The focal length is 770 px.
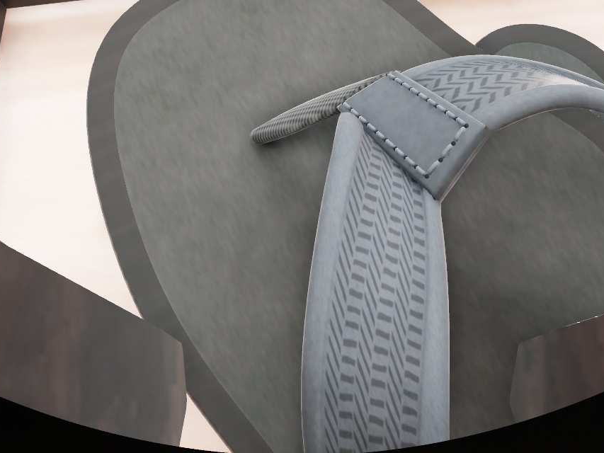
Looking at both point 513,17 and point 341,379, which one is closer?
point 341,379

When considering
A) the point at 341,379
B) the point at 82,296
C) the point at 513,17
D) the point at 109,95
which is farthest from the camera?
the point at 513,17

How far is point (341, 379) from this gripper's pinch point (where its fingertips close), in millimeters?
13

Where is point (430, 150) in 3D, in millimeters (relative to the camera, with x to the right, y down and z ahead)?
(24, -14, 147)

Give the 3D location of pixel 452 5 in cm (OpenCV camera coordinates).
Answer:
(4.9, -7.3, 25.4)

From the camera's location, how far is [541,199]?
177 millimetres

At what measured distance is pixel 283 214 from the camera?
17.8 cm

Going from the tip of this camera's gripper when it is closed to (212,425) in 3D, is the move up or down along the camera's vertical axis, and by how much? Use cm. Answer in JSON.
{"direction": "down", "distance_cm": 2.1}

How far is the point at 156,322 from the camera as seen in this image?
17.1cm

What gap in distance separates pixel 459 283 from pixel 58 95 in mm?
166

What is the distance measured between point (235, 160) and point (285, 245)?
0.024 metres

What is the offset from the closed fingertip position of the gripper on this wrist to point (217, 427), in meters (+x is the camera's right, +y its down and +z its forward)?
(-0.025, 0.021, 0.049)

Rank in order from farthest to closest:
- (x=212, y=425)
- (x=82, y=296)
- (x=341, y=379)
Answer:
(x=212, y=425) > (x=341, y=379) > (x=82, y=296)

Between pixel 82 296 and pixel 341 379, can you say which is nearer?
pixel 82 296

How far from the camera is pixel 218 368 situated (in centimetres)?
16.9

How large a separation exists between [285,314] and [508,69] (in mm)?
70

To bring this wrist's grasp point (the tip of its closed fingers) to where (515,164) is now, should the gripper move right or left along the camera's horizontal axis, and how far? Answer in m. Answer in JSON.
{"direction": "right", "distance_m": 0.042}

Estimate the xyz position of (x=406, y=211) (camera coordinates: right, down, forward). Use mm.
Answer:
(19, -3, 143)

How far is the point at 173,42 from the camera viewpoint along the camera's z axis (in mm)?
192

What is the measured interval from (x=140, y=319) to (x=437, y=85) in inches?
3.57

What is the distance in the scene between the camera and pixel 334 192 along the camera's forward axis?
0.142 m

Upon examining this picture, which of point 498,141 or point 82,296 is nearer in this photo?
point 82,296

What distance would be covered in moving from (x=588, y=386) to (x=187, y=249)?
0.106 metres

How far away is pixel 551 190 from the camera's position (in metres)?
0.178

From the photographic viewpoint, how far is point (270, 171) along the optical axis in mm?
181

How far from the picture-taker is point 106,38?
0.626ft

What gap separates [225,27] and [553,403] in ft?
0.425
